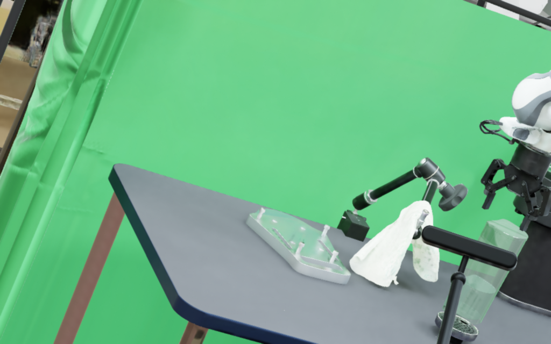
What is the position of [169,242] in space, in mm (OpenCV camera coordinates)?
(-202, 134, 3820)

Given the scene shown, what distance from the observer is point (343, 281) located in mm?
4011

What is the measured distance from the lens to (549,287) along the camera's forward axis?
14.337ft

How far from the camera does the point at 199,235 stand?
3.932 metres

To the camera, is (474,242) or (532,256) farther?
(532,256)

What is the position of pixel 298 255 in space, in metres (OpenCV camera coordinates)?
(0.047, 0.166, 4.000)

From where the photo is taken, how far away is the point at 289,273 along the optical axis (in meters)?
3.942

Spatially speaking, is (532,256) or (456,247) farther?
(532,256)

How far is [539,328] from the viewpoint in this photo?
4293mm

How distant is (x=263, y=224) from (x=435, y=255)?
1.170 feet

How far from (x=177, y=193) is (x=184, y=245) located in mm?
300

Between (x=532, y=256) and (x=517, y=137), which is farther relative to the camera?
(x=532, y=256)

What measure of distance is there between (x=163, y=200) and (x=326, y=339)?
0.543 meters

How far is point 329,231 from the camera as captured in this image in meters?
4.312

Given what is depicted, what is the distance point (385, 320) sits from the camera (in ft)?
12.853

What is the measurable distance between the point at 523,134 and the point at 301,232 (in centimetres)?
52.4

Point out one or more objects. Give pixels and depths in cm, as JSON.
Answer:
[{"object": "mounting plate", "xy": [282, 234], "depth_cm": 408.2}, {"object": "white cloth", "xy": [384, 256], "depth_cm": 406.4}, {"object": "round drip tray", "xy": [460, 335], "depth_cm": 392.8}]

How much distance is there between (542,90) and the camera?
377.8 centimetres
